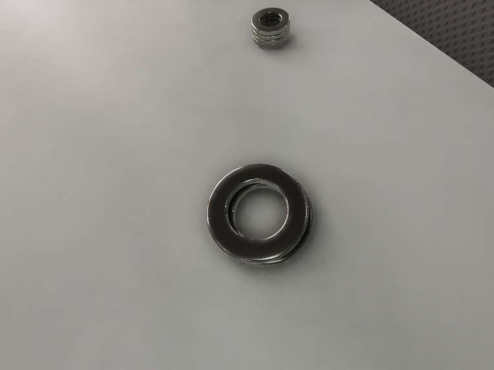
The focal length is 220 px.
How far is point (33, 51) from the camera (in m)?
0.13
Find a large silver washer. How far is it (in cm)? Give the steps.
Position in the image: (262, 252)
Endpoints: (206, 213), (308, 213)
Size in pixels = 308 - 206 = 102 px
True size ≈ 3.5 cm
Depth = focal length · true size / size in pixels = 220 · 3.5 / 102 = 7.5 cm
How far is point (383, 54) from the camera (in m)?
0.11
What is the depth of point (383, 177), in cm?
8.5
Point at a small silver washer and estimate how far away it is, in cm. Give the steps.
Position in the image: (285, 22)
Endpoints: (250, 21), (290, 21)
Size in pixels = 290 - 250 = 40 px
True size ≈ 2.0 cm
Depth = focal length · true size / size in pixels = 220 · 2.0 / 40 = 11.0 cm
